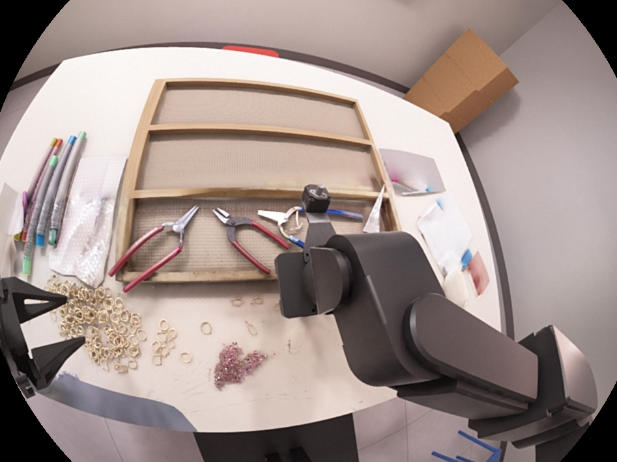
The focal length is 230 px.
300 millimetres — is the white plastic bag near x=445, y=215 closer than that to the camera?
no
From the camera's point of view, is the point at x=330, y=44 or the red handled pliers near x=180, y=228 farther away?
point at x=330, y=44
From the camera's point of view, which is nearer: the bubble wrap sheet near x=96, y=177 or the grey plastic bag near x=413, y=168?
bubble wrap sheet
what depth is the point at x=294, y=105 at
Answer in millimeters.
450
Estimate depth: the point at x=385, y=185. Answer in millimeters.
443
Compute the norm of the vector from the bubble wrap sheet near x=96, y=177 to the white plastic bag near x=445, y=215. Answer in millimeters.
748
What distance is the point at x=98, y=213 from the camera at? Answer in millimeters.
251
